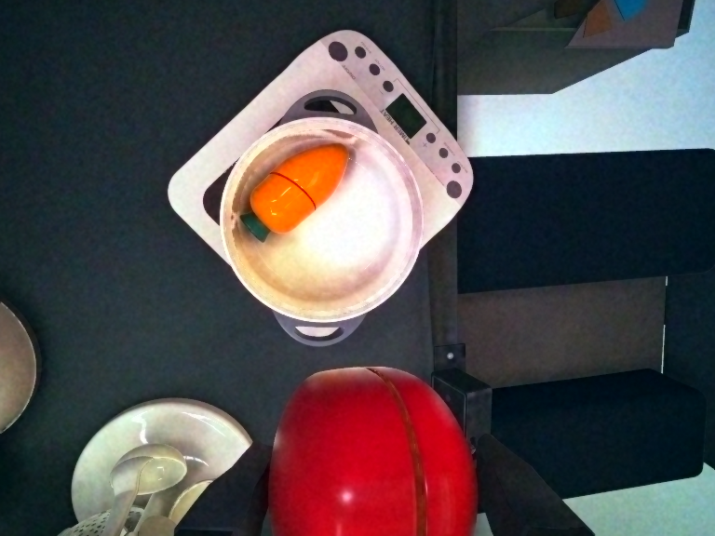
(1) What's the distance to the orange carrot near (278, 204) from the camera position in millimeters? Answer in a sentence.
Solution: That's 251 millimetres.
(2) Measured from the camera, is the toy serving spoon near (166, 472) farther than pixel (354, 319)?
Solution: yes
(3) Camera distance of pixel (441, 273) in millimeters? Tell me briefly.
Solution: 354 millimetres, roughly.
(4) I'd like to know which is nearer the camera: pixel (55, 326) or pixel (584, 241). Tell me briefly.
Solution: Pixel (55, 326), I think.
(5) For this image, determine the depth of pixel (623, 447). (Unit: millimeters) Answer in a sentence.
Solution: Its depth is about 564 millimetres.
